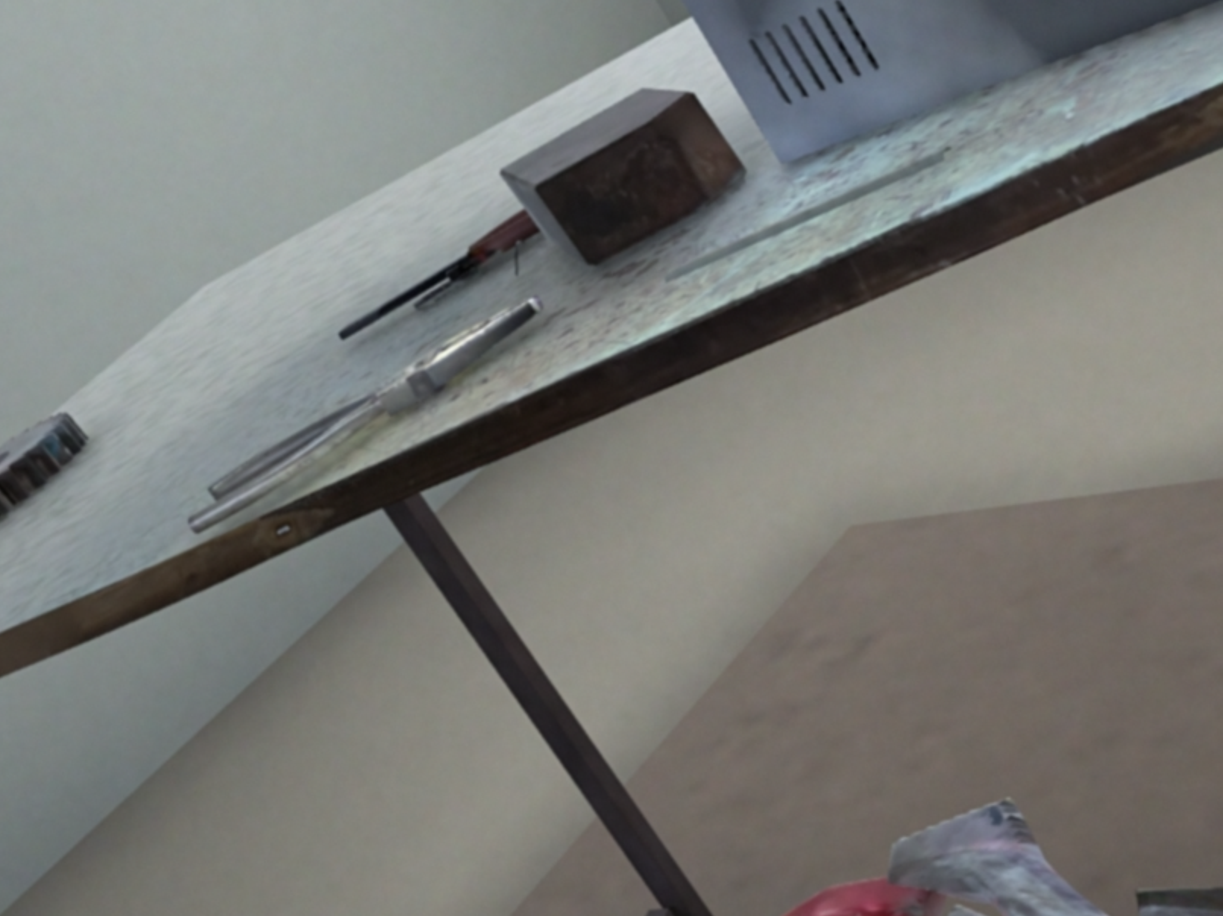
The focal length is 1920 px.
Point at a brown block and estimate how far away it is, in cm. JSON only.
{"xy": [587, 172], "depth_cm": 70.2}
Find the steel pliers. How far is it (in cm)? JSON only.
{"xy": [475, 340], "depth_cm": 68.6}
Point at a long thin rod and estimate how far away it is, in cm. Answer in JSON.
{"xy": [710, 255], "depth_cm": 62.4}
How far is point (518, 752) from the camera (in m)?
2.45
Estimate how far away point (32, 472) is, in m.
1.02
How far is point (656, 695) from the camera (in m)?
2.36
